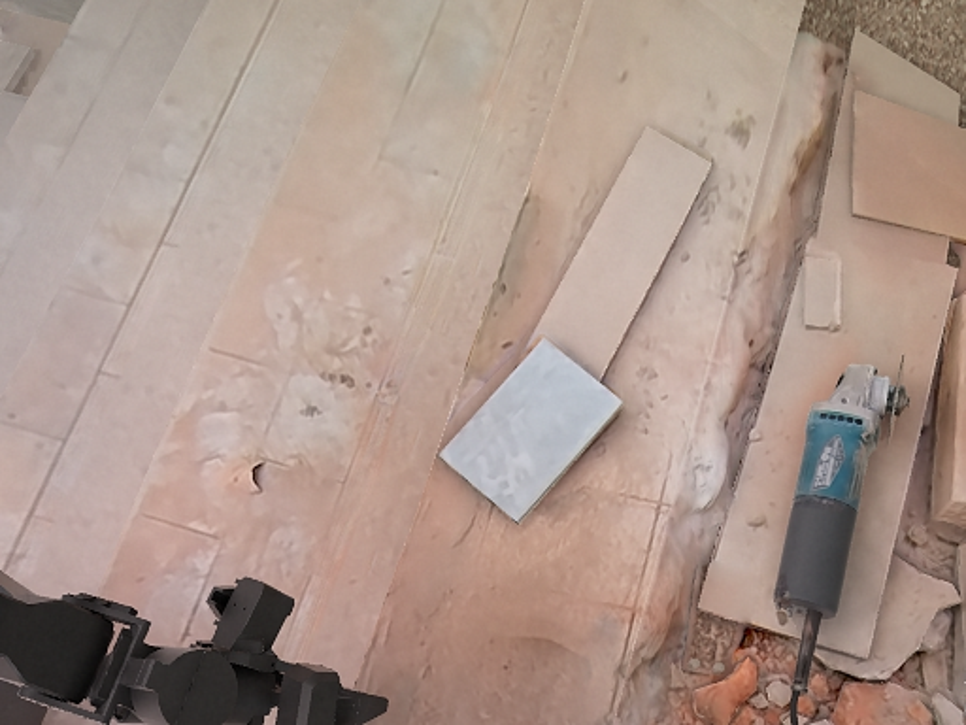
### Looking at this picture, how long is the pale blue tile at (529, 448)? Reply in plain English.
Looks like 16 cm.

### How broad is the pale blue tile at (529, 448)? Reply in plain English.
Approximately 10 cm.

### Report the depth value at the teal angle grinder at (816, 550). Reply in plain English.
Its depth is about 110 cm.

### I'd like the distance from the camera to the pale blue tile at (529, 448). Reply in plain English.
115 cm from the camera.

